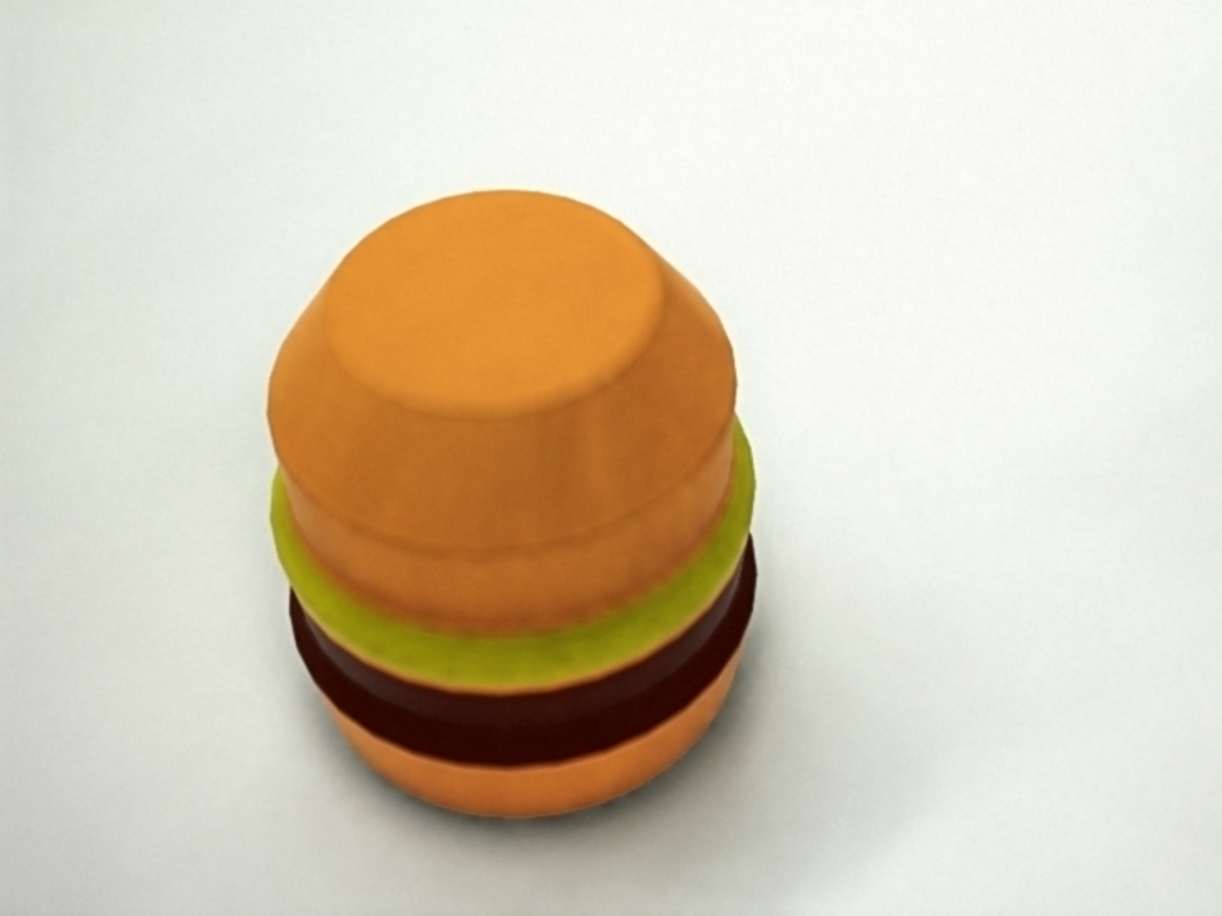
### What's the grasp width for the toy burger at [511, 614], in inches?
2.1 in

